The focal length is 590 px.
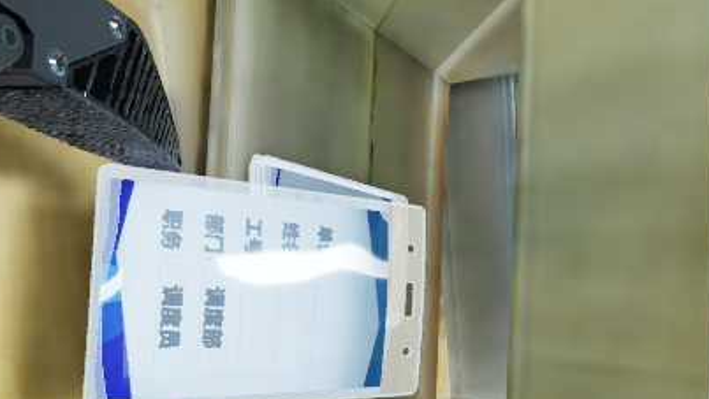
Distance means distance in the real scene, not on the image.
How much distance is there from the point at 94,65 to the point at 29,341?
11.3 centimetres

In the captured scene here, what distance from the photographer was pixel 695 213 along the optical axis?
0.147 meters

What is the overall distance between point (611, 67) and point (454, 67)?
231 millimetres

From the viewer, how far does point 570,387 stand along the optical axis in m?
0.158

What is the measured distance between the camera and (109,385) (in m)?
0.175

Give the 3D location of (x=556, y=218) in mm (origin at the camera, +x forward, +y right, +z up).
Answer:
(168, 59, -6)

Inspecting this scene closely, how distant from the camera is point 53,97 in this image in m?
0.132

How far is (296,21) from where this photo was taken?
11.50 inches

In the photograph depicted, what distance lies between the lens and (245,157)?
260 mm

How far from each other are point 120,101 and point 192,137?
0.116 m

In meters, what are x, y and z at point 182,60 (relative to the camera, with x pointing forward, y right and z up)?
(0.262, -0.071, 0.057)

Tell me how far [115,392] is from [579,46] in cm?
16.9

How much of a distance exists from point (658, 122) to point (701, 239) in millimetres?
33

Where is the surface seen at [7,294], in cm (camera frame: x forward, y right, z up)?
(19.8, -11.2, -3.2)

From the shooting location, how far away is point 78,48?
0.133 metres

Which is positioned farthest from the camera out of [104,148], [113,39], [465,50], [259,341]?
[465,50]

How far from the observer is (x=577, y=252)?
163 millimetres

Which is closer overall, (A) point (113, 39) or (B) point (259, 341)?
(A) point (113, 39)

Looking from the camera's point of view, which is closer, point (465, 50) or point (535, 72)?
point (535, 72)

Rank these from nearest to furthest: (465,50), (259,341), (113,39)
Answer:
(113,39)
(259,341)
(465,50)

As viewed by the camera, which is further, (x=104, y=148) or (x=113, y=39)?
(x=104, y=148)

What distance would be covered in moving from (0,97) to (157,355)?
8.5 centimetres

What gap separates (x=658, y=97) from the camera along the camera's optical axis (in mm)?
157
